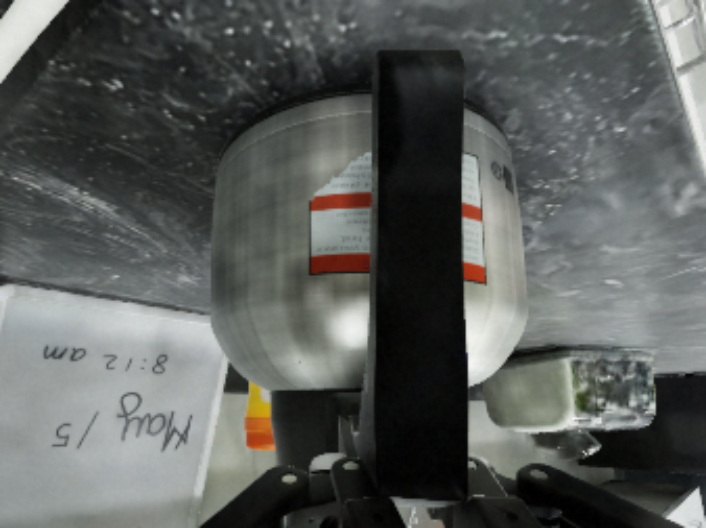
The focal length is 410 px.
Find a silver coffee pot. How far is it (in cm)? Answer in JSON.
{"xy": [349, 199], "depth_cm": 15.3}
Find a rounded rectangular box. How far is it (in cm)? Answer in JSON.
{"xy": [604, 395], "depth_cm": 83.9}
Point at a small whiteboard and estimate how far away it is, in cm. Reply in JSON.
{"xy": [107, 501], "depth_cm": 50.7}
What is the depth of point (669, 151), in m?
0.22
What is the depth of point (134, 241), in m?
0.33
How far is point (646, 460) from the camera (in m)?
1.53
